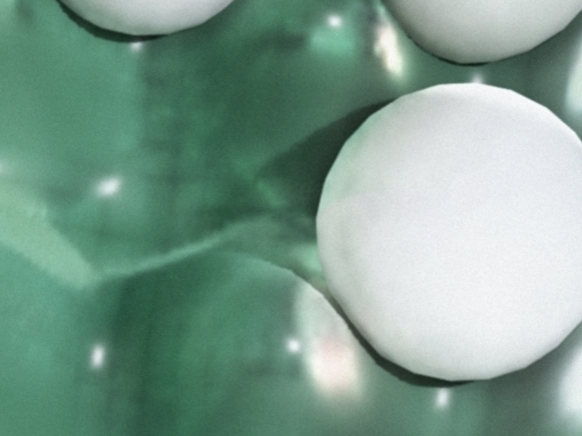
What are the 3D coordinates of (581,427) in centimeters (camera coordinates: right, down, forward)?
(4.1, 3.0, 52.5)

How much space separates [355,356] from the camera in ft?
1.733

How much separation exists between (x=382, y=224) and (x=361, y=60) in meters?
0.032

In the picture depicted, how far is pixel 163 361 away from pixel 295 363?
0.027 metres

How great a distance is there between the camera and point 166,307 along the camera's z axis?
0.546m

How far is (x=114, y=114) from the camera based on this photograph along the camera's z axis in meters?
0.562

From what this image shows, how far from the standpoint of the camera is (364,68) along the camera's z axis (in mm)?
537

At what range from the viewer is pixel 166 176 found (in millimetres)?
566

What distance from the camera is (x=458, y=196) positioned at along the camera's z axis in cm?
51.0

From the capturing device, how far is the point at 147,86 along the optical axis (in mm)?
561

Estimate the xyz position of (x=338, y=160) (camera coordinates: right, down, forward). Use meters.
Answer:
(0.007, -0.008, 0.530)

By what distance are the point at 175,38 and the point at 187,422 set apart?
0.198 ft

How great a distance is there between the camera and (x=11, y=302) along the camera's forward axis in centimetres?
53.2

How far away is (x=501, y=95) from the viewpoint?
524 mm

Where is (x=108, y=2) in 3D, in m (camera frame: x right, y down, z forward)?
(-0.027, -0.032, 0.538)
